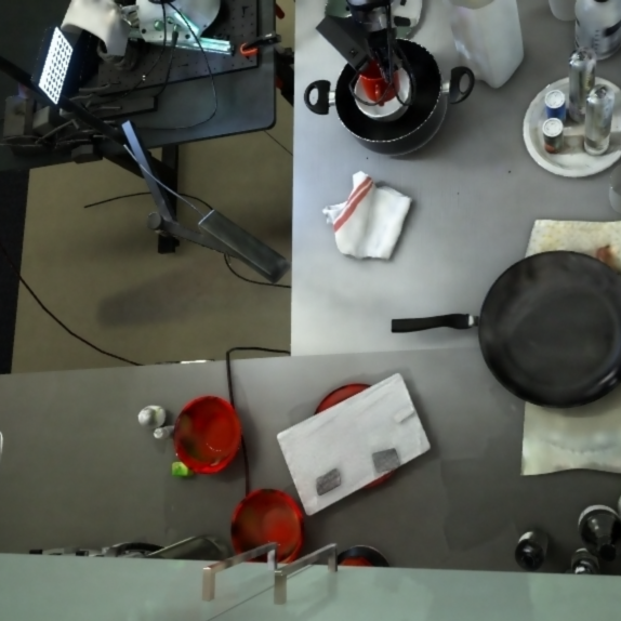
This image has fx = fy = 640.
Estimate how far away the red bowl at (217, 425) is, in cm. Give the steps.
Real size ≈ 16.9 cm
Edges: (207, 395), (207, 473)
Size in pixels = 473 − 395 = 78 px
Distance = focal length × real size ÷ size in pixels = 640 × 16.9 ÷ 78 = 138.7 cm
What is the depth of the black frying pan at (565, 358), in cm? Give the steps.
Real size ≈ 28.3 cm
Edges: (497, 279), (556, 407)
Size in pixels = √((556 − 497)² + (407 − 279)²) = 141 px
Distance = focal length × real size ÷ size in pixels = 640 × 28.3 ÷ 141 = 128.5 cm
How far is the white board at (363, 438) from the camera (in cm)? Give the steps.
Real size ≈ 30.6 cm
Edges: (291, 475), (416, 412)
Size in pixels = √((416 − 291)² + (475 − 412)²) = 140 px
Distance = focal length × real size ÷ size in pixels = 640 × 30.6 ÷ 140 = 139.9 cm
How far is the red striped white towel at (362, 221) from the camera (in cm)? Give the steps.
Real size ≈ 18.4 cm
Edges: (344, 256), (381, 187)
Size in pixels = √((381 − 344)² + (256 − 187)²) = 78 px
Distance = focal length × real size ÷ size in pixels = 640 × 18.4 ÷ 78 = 151.0 cm
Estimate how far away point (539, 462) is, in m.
1.283
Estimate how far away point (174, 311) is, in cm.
262.7
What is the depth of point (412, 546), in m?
1.321
